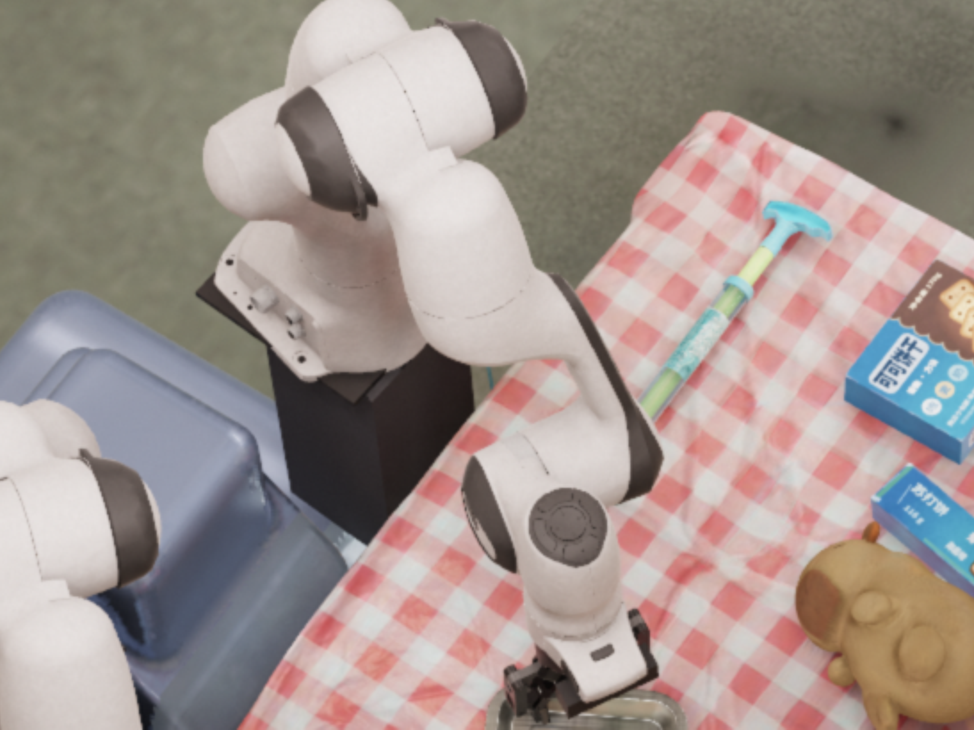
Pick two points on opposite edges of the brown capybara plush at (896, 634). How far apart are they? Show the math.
Actual span ≈ 14.0 cm
Endpoints: (840, 687), (951, 584)
Apparent span = √((951 - 840)² + (687 - 584)²) = 151 px
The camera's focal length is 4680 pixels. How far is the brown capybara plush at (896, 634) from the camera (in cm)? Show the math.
Depth = focal length · actual span / apparent span = 4680 · 14.0 / 151 = 433.9 cm
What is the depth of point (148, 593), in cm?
440.8
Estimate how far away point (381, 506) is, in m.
4.706
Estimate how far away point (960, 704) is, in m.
4.247
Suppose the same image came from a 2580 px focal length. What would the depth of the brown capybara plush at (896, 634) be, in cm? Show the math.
Depth = focal length · actual span / apparent span = 2580 · 14.0 / 151 = 239.2 cm
